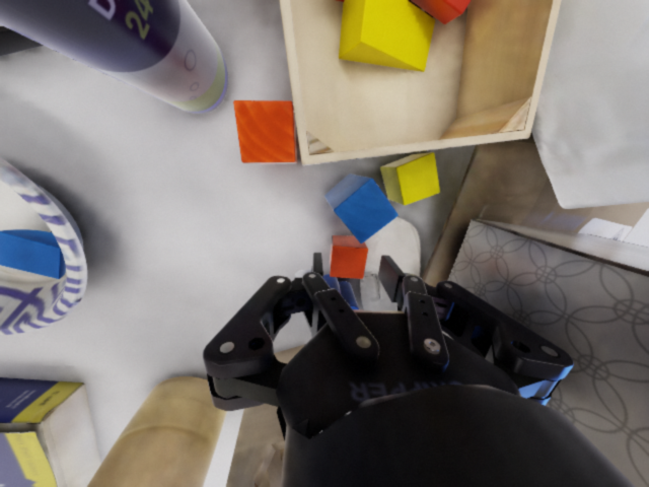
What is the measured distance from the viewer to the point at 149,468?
165 mm

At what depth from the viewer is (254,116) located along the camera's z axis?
0.101m

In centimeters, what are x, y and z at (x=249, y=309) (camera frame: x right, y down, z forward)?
(-3.4, 3.0, 9.1)

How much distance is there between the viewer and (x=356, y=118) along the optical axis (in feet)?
0.509

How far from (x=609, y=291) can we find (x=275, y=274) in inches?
7.89

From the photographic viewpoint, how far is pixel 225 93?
14.0 centimetres

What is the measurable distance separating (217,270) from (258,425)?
138 millimetres

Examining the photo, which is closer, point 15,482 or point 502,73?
point 502,73

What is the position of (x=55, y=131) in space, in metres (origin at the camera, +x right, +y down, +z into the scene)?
(-0.191, -0.079, 0.143)

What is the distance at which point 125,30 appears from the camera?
6.7cm

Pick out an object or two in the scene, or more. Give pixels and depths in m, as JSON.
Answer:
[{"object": "red block", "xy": [351, 261], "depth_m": 0.168}, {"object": "wooden open box", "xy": [380, 111], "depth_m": 0.155}, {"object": "yellow block", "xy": [410, 186], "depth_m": 0.150}, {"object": "blue block", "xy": [355, 207], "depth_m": 0.122}, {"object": "yellow wedge", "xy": [394, 25], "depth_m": 0.126}]

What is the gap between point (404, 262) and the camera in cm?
20.2

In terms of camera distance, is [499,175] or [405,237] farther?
[405,237]

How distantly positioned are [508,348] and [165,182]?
0.234m

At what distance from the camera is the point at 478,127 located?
132mm

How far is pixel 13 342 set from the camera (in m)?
0.199

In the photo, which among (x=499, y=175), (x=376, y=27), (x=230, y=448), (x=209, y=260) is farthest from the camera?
(x=230, y=448)

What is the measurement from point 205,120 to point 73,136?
0.093 meters
